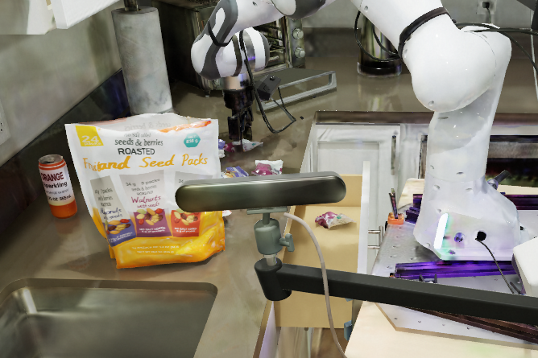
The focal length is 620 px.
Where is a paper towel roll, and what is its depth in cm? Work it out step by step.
Position in the image: (136, 40)
Opposite edges: (120, 64), (165, 57)
Span in the image = sqrt((165 - 120)^2 + (64 - 57)^2) = 46 px
Actual span ≈ 12.6 cm
Distance = focal length * actual span / span in the image = 620 * 12.6 / 46 = 169.8 cm
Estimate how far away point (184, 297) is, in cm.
120.1
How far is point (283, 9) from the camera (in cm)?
110.7
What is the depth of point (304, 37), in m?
2.452
